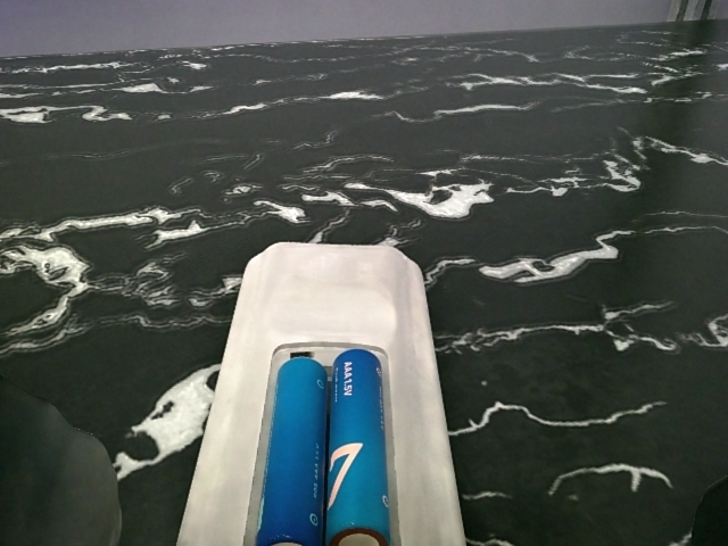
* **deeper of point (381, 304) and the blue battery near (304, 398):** point (381, 304)
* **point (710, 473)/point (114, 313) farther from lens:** point (114, 313)
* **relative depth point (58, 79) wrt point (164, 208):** 118 mm
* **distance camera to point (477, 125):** 330 mm
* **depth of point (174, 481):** 142 mm
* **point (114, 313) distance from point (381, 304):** 79 mm
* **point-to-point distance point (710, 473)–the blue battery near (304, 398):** 93 mm
